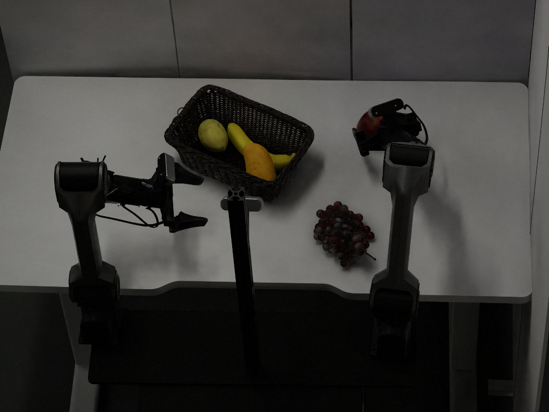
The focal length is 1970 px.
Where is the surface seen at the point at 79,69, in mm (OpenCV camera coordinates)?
(-449, -314, 4533)

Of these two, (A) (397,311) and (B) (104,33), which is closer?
(A) (397,311)

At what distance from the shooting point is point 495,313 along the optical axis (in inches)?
195.82

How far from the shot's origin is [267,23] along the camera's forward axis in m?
4.363

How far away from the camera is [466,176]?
4300 mm

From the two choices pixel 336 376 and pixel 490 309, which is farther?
pixel 490 309

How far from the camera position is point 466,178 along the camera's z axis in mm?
4296

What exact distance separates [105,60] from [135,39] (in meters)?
0.104

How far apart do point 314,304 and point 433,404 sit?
41.8cm

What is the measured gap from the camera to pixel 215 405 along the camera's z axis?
396.8cm

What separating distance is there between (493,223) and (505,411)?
2.453ft

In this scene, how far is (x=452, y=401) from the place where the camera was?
479.0 cm

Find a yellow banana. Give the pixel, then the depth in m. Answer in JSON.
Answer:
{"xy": [236, 138], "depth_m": 4.340}

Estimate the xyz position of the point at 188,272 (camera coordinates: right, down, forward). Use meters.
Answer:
(-0.181, 0.140, 4.181)

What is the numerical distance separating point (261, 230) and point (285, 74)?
0.440m

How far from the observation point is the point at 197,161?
4.281 meters

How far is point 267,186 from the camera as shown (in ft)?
13.760

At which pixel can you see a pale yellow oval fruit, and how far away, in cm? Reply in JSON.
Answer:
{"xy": [209, 135], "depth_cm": 432.0}

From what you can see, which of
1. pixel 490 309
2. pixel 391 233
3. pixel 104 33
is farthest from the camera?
pixel 490 309

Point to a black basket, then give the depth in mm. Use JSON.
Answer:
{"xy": [235, 175], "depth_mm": 4217}
